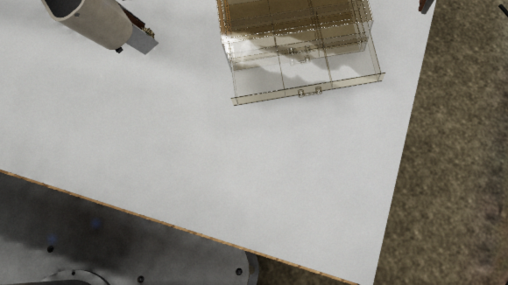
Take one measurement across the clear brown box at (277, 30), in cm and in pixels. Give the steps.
Real size ≈ 23.1 cm
Endpoints: (220, 39), (373, 17)
Size in the image = √((373 - 220)² + (39 - 17)²) = 155 px
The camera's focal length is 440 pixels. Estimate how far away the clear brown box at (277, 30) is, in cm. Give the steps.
Distance from the camera = focal length · real size / size in the image = 440 · 23.1 / 155 = 65.6 cm
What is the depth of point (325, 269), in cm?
62.6
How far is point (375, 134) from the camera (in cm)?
69.9
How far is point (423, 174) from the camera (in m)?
1.261
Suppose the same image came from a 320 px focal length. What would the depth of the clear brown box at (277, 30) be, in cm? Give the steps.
Distance from the camera = focal length · real size / size in the image = 320 · 23.1 / 155 = 47.7 cm
